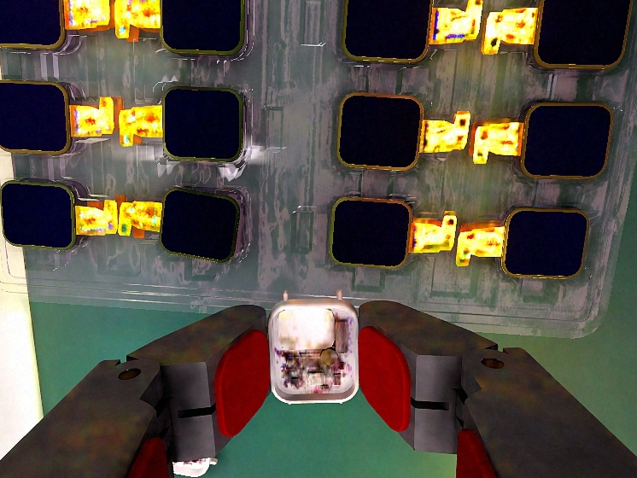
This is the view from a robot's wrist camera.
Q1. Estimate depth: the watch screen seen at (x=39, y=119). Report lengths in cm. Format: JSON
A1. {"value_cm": 19.0}

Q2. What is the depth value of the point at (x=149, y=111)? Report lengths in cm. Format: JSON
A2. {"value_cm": 18.9}

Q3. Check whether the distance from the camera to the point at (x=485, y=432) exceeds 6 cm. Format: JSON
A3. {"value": true}

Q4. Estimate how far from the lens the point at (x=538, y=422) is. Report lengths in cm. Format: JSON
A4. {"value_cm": 8.5}

